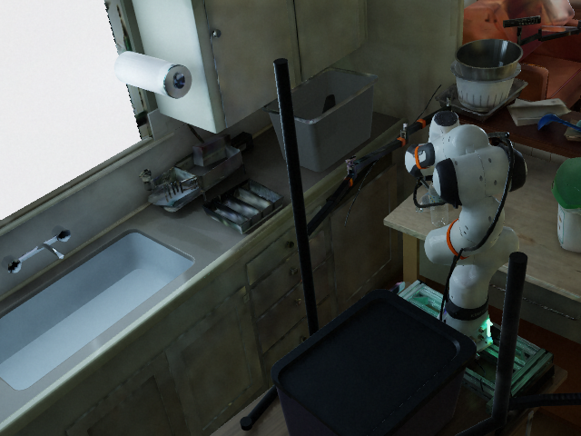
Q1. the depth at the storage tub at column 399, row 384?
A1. 5.6ft.

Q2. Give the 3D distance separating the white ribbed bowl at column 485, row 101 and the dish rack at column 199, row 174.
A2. 3.8ft.

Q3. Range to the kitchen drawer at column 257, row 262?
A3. 8.5ft.

